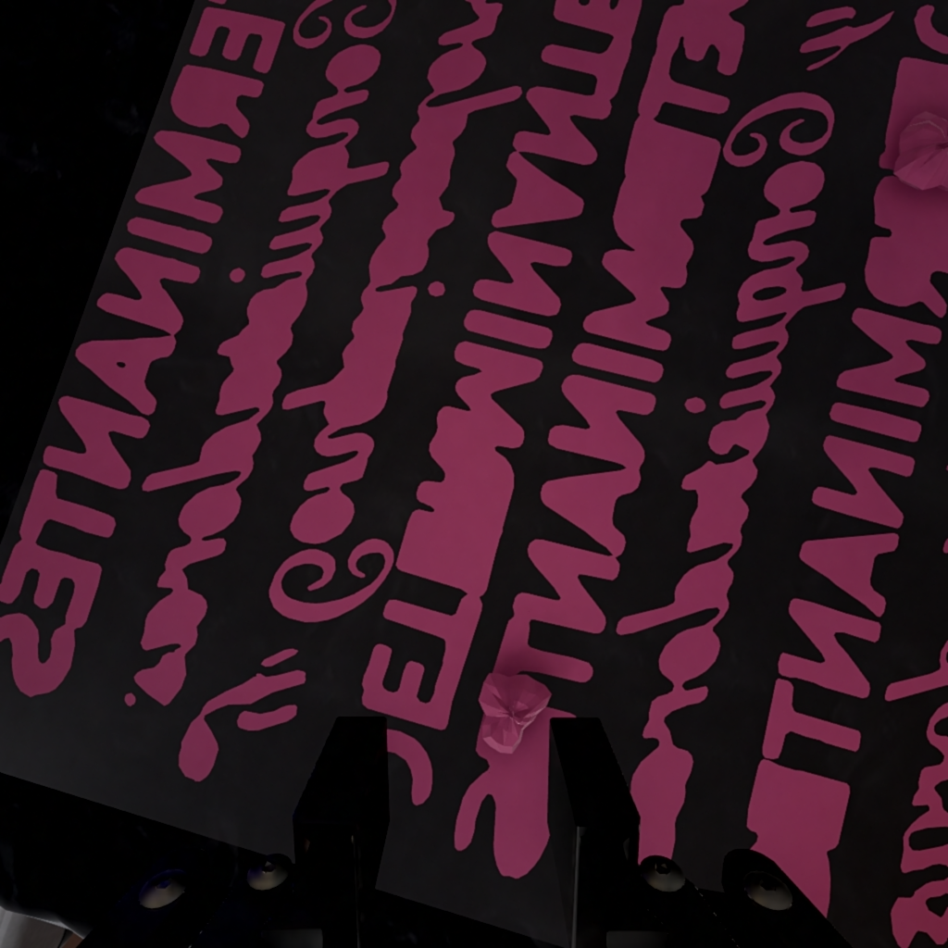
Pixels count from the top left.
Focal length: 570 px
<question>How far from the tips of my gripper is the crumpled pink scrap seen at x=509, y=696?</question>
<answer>roughly 3.8 cm</answer>
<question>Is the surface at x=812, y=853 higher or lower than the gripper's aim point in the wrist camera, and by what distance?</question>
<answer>down by 4.3 cm</answer>
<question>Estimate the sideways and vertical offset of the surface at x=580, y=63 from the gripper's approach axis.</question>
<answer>right by 2.7 cm / up by 13.5 cm</answer>
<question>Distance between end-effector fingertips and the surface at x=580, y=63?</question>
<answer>roughly 16.2 cm</answer>
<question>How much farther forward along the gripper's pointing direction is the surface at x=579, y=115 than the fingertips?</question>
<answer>roughly 8.0 cm</answer>
